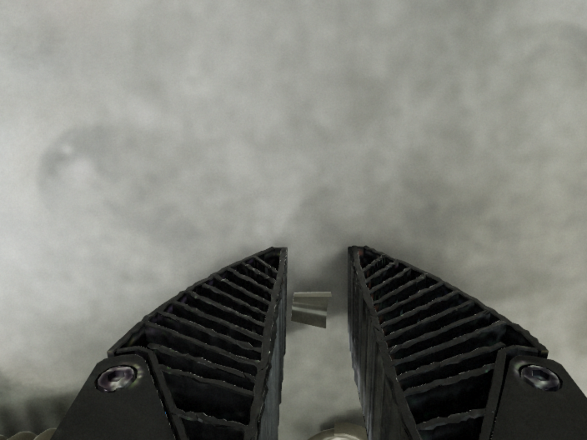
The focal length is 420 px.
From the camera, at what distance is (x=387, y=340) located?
0.068m

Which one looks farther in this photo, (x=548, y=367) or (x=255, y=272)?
(x=255, y=272)

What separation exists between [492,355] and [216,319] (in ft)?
0.150

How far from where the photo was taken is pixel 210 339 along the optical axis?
71mm

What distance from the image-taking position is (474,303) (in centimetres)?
7.8

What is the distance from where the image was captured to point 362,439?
0.116m

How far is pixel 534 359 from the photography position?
0.210 ft

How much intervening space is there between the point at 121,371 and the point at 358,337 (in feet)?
0.154

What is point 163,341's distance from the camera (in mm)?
73

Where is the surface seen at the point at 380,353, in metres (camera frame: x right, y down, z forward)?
(0.013, 0.021, 0.065)

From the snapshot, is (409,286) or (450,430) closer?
(450,430)

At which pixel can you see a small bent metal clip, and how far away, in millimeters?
(315, 302), 108 millimeters

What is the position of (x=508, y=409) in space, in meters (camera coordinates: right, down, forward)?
(0.028, 0.025, 0.055)

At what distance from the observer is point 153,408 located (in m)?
0.056

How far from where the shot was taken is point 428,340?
6.9 cm

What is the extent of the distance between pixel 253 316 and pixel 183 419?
2.6cm

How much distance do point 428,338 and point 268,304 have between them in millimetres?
29

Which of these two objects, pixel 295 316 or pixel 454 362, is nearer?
pixel 454 362
